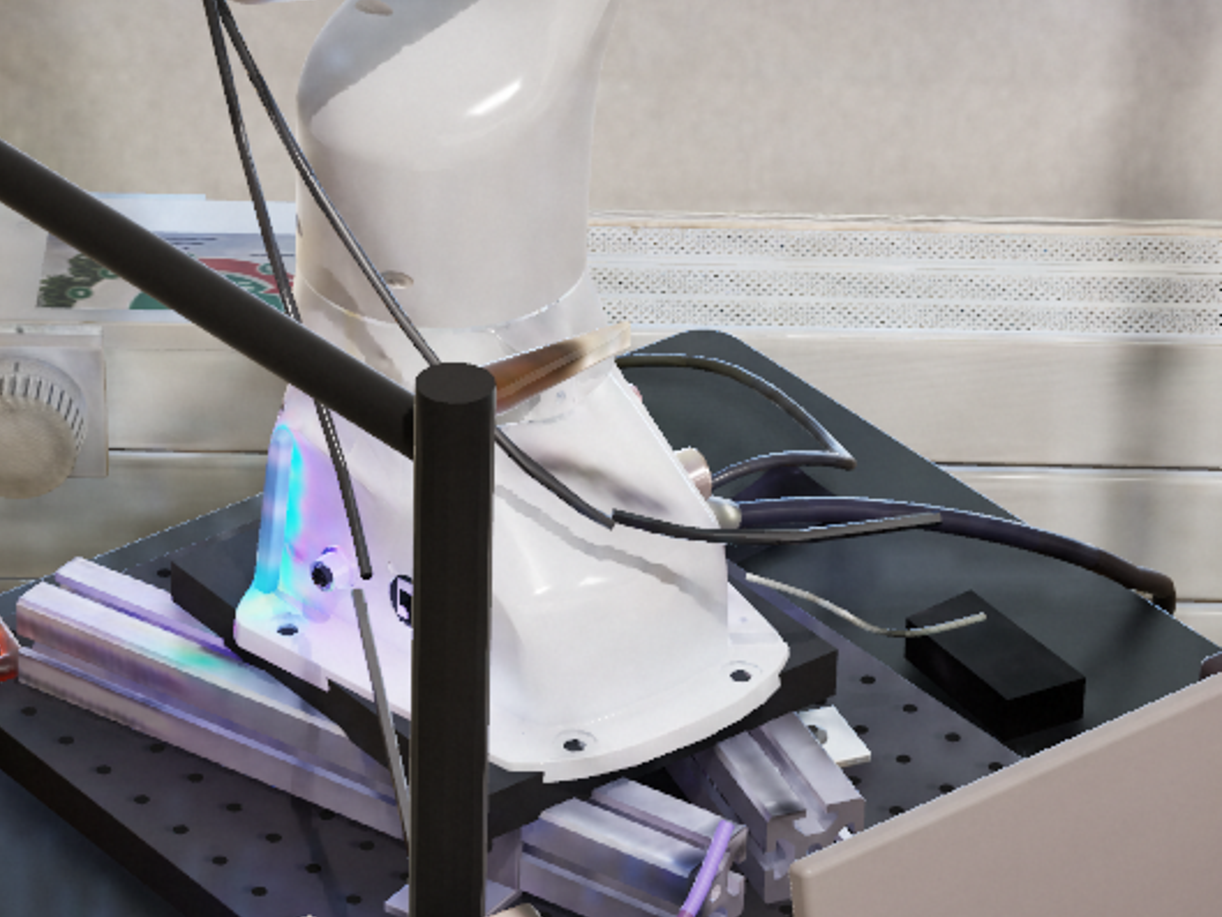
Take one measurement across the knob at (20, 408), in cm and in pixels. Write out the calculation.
Physical span ≈ 6.8 cm
Edges: (20, 356), (20, 498)
Apparent span = 498 − 356 = 142 px
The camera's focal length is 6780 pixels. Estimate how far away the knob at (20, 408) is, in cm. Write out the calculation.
Distance from the camera = focal length × physical span / apparent span = 6780 × 6.8 / 142 = 324.7 cm
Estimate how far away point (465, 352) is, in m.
2.528
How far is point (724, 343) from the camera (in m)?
2.935
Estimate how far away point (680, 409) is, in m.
2.888
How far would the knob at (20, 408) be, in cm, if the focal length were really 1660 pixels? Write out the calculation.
Distance from the camera = focal length × physical span / apparent span = 1660 × 6.8 / 142 = 79.5 cm
